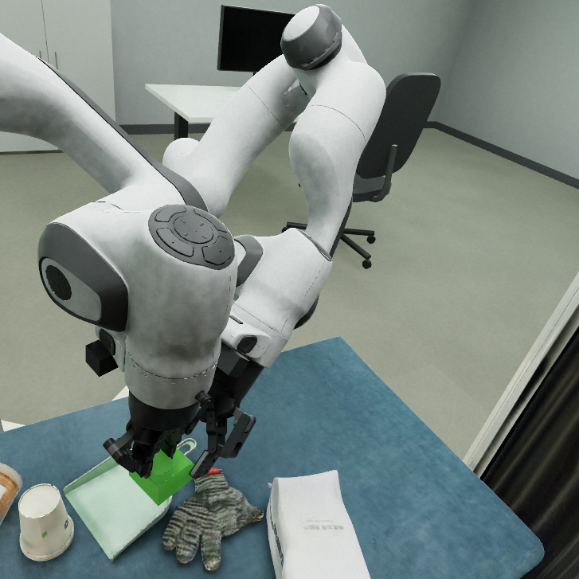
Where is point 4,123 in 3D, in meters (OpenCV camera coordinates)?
(-0.271, -0.158, 0.450)

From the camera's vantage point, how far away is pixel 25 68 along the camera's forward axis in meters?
0.429

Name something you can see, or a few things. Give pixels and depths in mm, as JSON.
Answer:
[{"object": "grey knitted glove", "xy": [220, 511], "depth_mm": 724}, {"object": "white cup", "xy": [37, 534], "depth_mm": 614}, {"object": "white tissue pack", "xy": [313, 537], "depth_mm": 623}]

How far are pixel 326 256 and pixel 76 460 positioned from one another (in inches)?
21.14

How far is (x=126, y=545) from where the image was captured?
0.661 metres

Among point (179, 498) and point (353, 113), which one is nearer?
point (353, 113)

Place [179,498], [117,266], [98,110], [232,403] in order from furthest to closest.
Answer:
[179,498] → [232,403] → [98,110] → [117,266]

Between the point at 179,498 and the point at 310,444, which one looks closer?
the point at 179,498

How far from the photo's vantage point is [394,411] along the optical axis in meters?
0.991

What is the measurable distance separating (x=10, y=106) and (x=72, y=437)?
57.9cm

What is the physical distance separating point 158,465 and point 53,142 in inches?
14.96

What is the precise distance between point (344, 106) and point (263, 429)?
57.8 cm

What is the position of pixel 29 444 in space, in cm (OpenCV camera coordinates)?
(-43.8, 26.2, 78.4)

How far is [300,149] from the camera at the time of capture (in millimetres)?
713

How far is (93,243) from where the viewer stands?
381mm

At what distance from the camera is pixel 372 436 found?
92.5 centimetres

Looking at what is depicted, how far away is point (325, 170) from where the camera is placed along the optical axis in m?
0.709

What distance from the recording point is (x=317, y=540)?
62.1 centimetres
